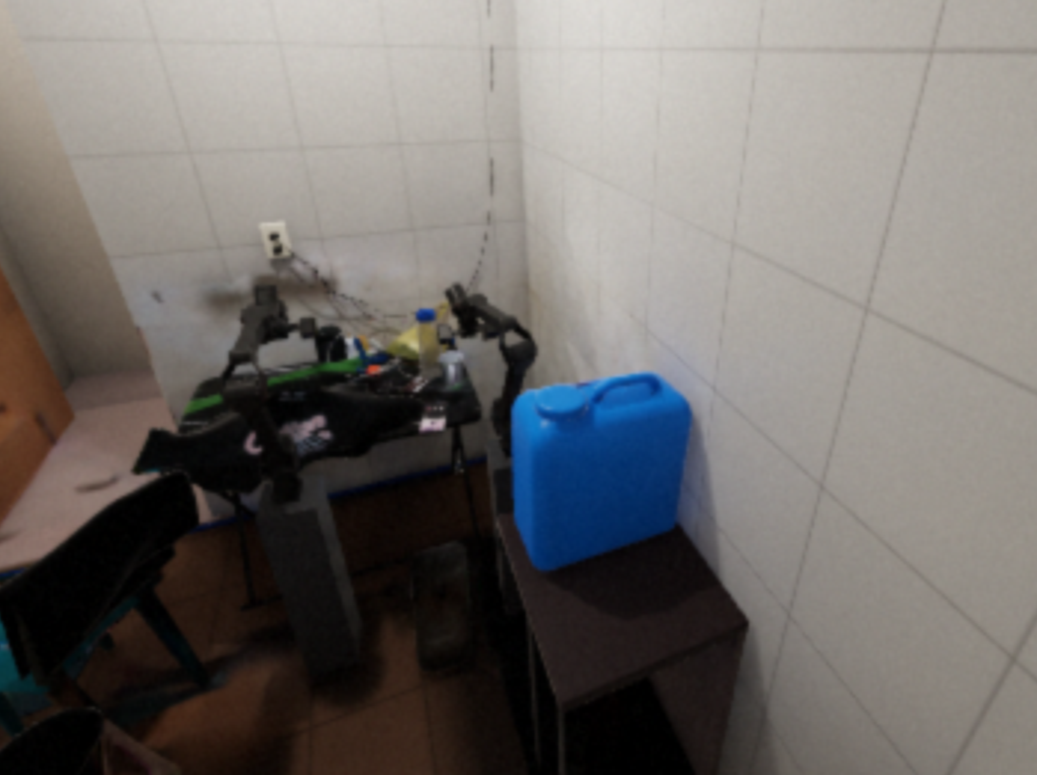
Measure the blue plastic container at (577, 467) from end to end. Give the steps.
Actual size ≈ 37.6 cm
Edges: (514, 484), (686, 455)
Apparent size = √((686 − 514)² + (484 − 455)²) = 174 px
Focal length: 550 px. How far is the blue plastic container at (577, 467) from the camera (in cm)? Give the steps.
Distance from the camera = focal length × actual size / apparent size = 550 × 37.6 / 174 = 118.9 cm
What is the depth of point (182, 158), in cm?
169.2
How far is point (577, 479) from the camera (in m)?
1.11
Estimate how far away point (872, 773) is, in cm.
86.4
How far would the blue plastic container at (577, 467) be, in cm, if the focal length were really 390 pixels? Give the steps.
Distance from the camera = focal length × actual size / apparent size = 390 × 37.6 / 174 = 84.3 cm
